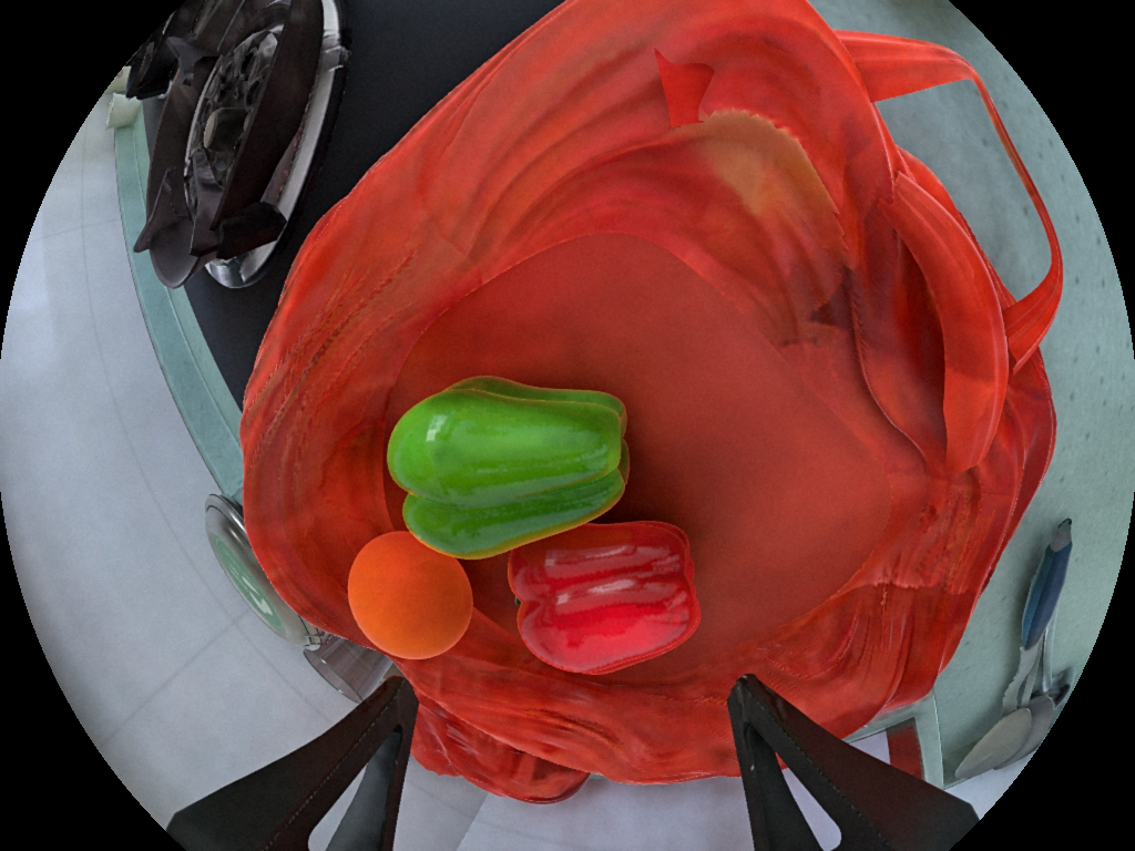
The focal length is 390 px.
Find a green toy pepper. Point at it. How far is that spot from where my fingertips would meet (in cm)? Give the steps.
Where the fingertips would meet: pixel (573, 700), depth ≈ 8.8 cm
Green toy pepper: pixel (486, 433), depth ≈ 11.1 cm
Ahead = object depth − fingertip depth = 11.1 − 8.8 = 2.3 cm
Right of the fingertips ≈ -2.5 cm
Down from the fingertips ≈ -7.2 cm
Total distance = √(ahead² + right² + down²) = √(2.3² + (-2.5)² + (-7.2)²) = 8.0 cm
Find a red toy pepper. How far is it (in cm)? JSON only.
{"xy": [604, 626], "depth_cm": 13.4}
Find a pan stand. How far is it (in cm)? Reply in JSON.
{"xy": [221, 224], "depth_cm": 12.5}
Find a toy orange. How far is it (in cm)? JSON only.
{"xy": [392, 586], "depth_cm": 17.6}
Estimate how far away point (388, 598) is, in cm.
17.2
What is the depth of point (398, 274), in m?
0.143
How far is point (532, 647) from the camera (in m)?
0.143
